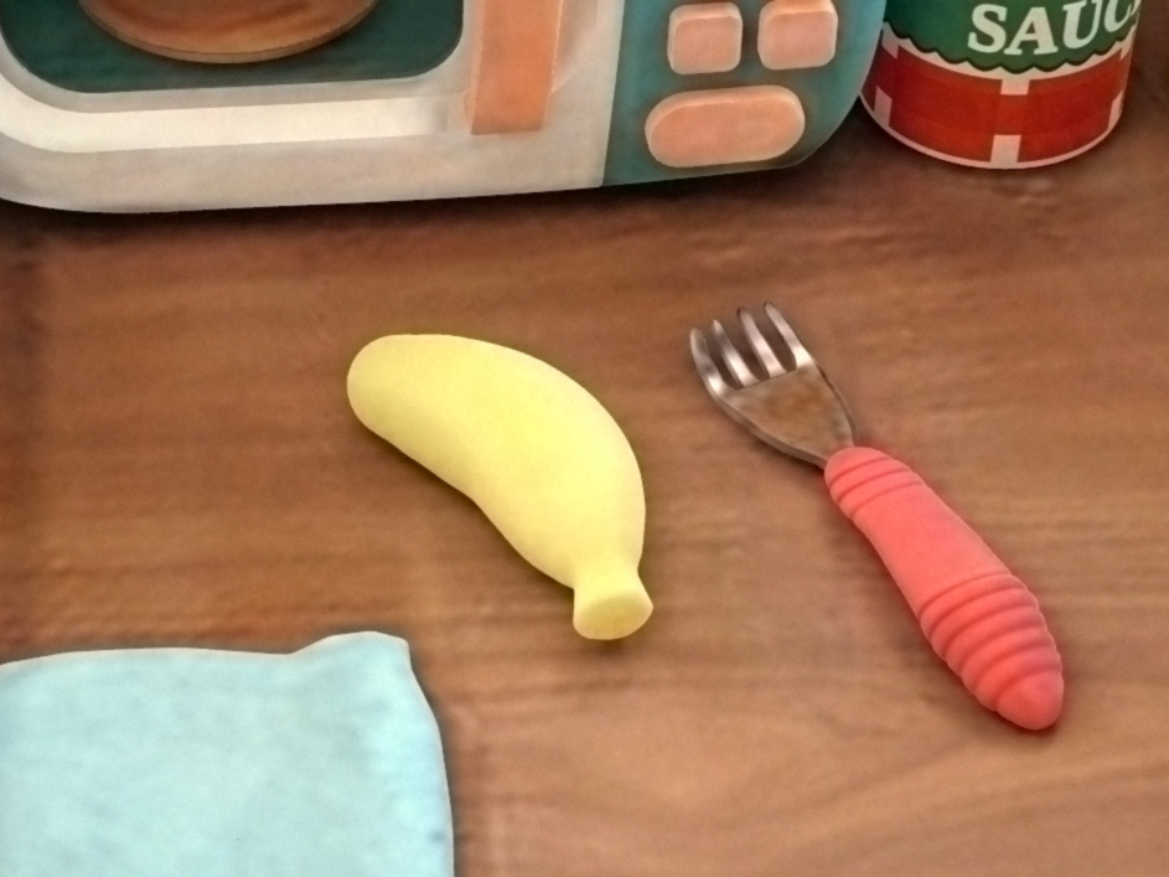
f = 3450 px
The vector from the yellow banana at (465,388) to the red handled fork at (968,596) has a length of 11.5 cm.
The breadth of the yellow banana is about 3.5 cm.
